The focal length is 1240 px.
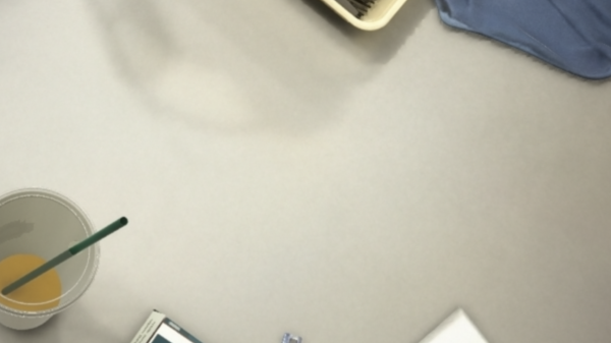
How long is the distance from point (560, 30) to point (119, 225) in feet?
1.95

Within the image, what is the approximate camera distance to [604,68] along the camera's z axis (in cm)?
125.1

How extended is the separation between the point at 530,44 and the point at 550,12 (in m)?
0.05

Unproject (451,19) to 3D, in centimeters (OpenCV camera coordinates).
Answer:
(14.5, -15.0, 122.2)

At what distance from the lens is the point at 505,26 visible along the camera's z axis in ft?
4.05

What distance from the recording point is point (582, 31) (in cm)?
125.9

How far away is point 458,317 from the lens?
1.14m

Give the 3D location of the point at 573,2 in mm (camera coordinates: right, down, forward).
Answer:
(276, -174, 1270)

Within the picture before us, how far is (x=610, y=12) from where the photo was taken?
1.28m

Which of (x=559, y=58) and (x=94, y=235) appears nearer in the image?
(x=94, y=235)

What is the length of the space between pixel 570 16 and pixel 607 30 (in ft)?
0.14

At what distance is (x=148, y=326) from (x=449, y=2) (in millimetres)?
442

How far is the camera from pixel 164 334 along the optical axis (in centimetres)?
104.8

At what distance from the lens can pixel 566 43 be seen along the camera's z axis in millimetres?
1252

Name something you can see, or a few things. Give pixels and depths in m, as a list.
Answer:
- drinking straw (104, 232): 0.859 m

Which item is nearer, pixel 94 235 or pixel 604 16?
pixel 94 235

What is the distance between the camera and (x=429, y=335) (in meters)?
1.12
